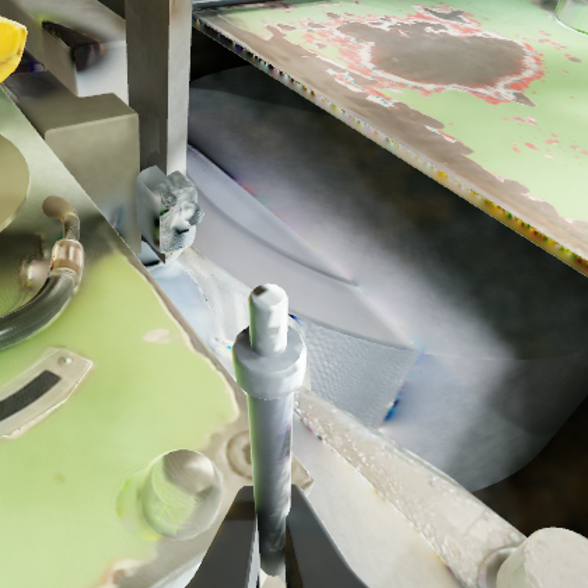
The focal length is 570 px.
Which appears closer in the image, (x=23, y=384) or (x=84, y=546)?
(x=84, y=546)

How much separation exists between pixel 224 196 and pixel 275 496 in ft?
1.088

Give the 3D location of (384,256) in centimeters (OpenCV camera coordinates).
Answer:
(5.7, -2.3, 37.8)

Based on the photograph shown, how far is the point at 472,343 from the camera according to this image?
33.8cm

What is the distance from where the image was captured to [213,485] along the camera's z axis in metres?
0.148

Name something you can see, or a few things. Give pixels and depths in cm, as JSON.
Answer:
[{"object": "black hose", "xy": [70, 256], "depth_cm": 19.6}]

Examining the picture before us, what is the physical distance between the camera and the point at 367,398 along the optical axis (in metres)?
0.360

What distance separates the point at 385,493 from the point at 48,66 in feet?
0.932

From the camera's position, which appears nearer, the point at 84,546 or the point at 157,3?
the point at 84,546

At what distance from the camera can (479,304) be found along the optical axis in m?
0.360

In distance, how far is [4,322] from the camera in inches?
6.87

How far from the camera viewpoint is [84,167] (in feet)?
0.947

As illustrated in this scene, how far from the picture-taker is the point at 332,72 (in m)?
0.356

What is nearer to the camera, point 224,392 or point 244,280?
point 224,392

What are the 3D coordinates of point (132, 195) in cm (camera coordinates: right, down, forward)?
(-9.2, -5.5, 31.9)

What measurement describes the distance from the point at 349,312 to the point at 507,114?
14.7 cm

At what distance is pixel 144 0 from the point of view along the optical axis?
265mm

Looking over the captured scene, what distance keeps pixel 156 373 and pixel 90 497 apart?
0.046m
